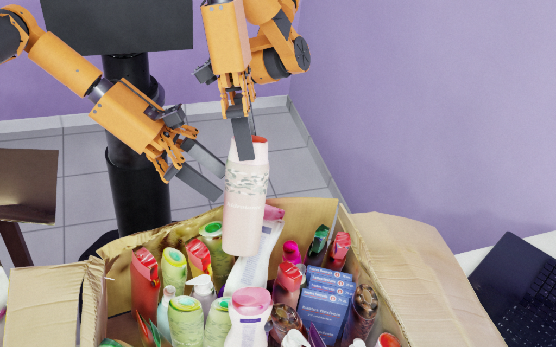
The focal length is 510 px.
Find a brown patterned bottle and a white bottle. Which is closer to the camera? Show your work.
Brown patterned bottle: pixel (367, 314), depth ~ 80.1 cm
White bottle: pixel (248, 312), depth ~ 72.1 cm
Comparison: 72.1 < 80.1
Closer to the camera: white bottle
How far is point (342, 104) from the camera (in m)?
2.43
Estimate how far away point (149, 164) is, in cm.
128.9
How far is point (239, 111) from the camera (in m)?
0.63
